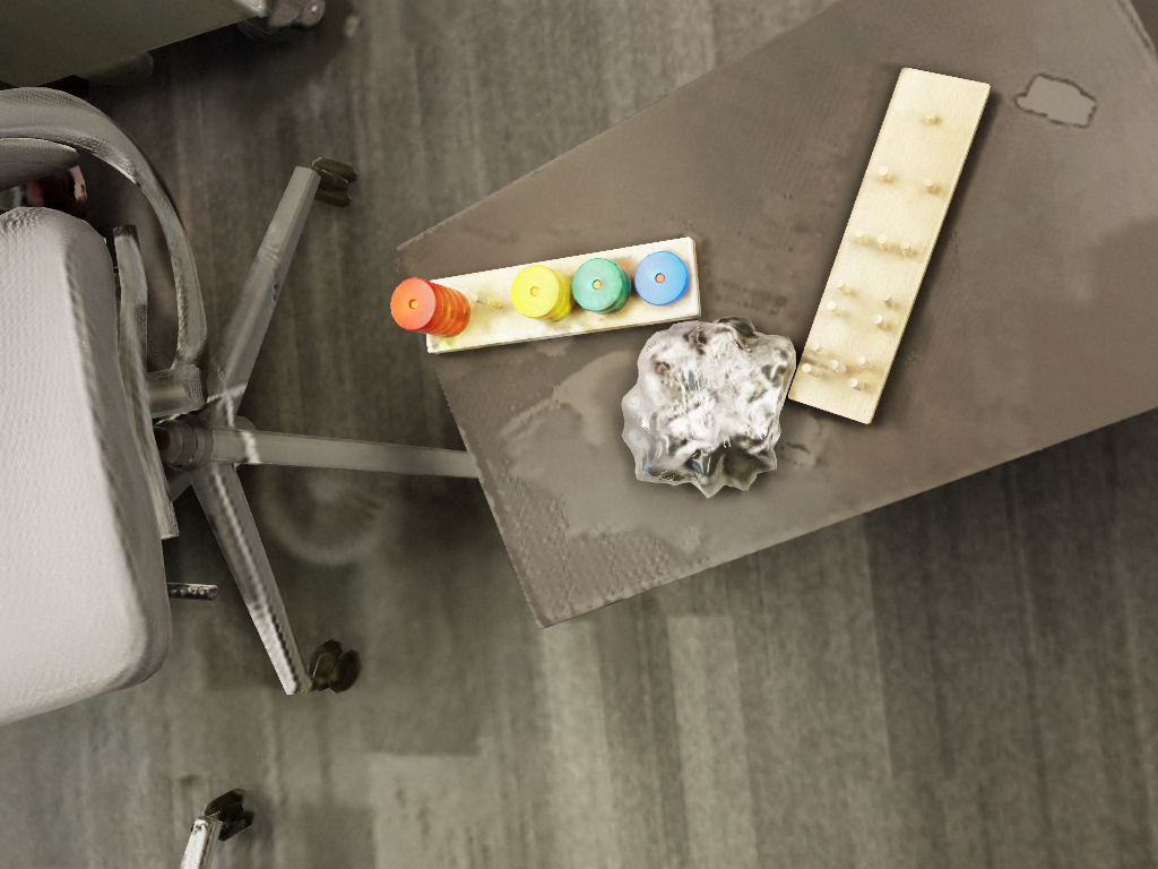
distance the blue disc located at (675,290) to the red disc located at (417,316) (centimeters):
17.6
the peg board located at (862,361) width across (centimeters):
5.4
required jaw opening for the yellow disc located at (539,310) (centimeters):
3.7
